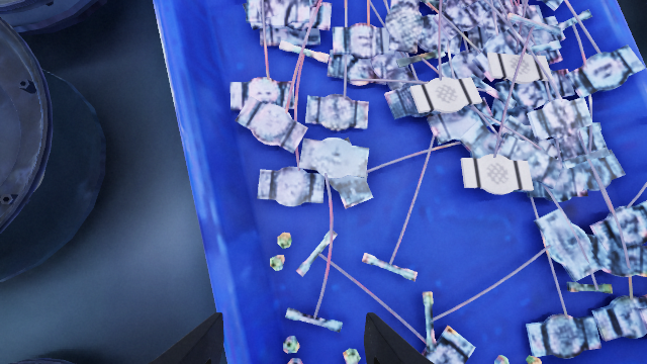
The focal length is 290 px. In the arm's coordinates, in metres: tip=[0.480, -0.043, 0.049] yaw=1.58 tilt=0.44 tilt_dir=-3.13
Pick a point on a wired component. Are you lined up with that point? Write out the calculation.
Wired component: pixel (582, 78)
Where the gripper would land: (297, 289)
Gap right in the picture ≈ 0.172 m
Gap up in the picture ≈ 0.132 m
Picture right, in the arm's axes = (cos(yaw), sin(yaw)) = (cos(1.58), sin(1.58)) = (-0.009, 1.000)
Picture up, in the arm's axes = (-sin(yaw), cos(yaw)) = (-1.000, -0.009)
Move = gap right * picture right + gap up * picture up = 0.172 * (-0.009, 1.000) + 0.132 * (-1.000, -0.009) = (-0.134, 0.171) m
Goal = tip + move = (0.480, -0.043) + (-0.134, 0.171) = (0.346, 0.128) m
Length of the move = sqrt((-0.134)^2 + 0.171^2) = 0.217 m
Lined up (within 0.02 m)? 0.217 >= 0.02, so no
